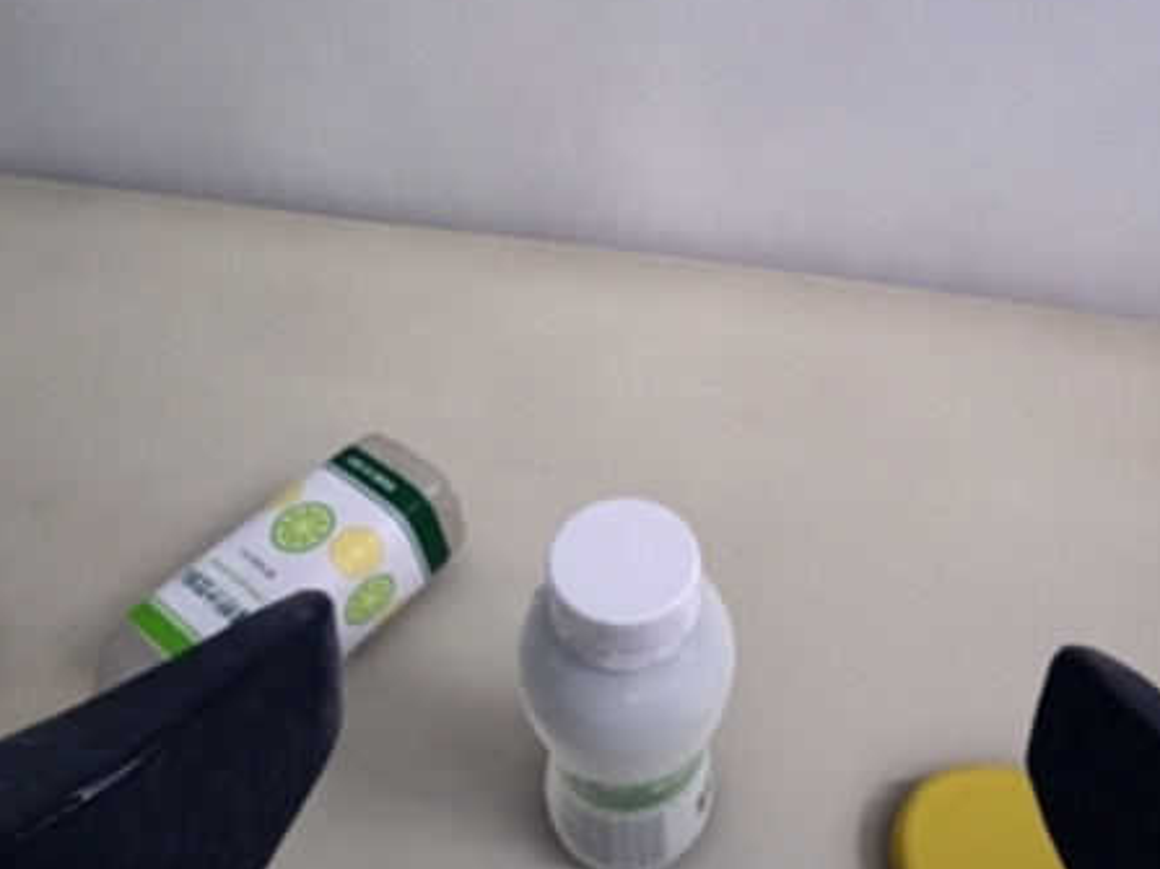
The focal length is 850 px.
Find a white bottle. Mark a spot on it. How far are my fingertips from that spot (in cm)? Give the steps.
Where the fingertips would meet: pixel (694, 674), depth ≈ 12.2 cm
White bottle: pixel (621, 823), depth ≈ 28.5 cm
Ahead = object depth - fingertip depth = 28.5 - 12.2 = 16.3 cm
Right of the fingertips ≈ -2.6 cm
Down from the fingertips ≈ 9.1 cm
Distance = √(ahead² + right² + down²) = √(16.3² + (-2.6)² + 9.1²) = 18.8 cm
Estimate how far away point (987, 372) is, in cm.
52.1
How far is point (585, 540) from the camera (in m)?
0.22
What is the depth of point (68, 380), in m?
0.48
